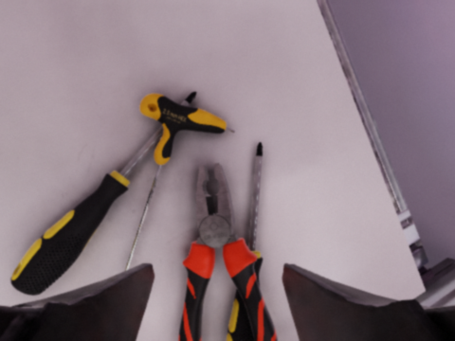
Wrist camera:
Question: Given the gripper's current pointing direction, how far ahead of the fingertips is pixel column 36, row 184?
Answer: 7.0 centimetres.

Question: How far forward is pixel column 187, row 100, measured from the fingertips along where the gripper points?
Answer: 12.8 centimetres.

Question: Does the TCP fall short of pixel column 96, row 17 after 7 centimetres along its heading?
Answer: Yes.

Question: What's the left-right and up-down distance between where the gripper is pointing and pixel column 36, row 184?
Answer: 14.7 centimetres left, 0.7 centimetres up.

